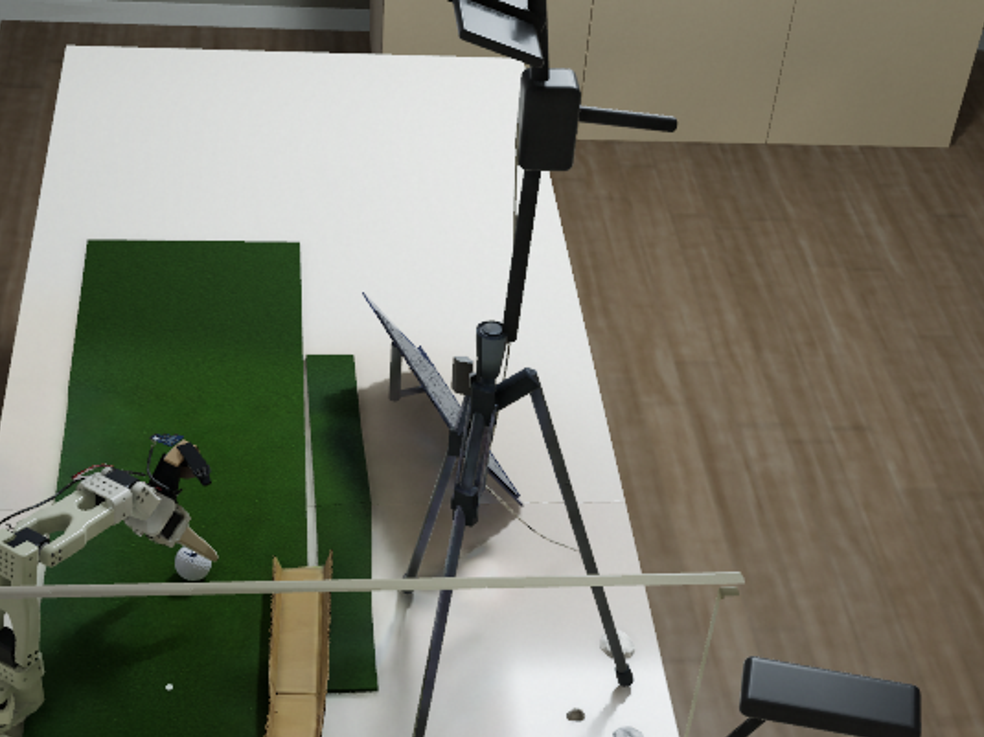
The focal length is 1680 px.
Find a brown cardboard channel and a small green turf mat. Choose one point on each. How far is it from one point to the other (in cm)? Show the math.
Brown cardboard channel: pixel (298, 686), depth ≈ 189.6 cm
Small green turf mat: pixel (330, 377), depth ≈ 231.1 cm
Difference in the image plane ≈ 38.6 cm
Depth difference = 231.1 - 189.6 = 41.5 cm
Straight-line distance = √(difference in the image plane² + depth difference²) = √(38.6² + 41.5²) = 56.7 cm
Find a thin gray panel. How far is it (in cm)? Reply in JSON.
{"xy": [447, 399], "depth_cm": 218.4}
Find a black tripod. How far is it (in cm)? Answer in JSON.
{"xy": [536, 114], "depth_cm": 140.8}
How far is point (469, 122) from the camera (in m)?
2.867
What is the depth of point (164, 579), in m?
2.001
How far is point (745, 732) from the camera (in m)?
1.425
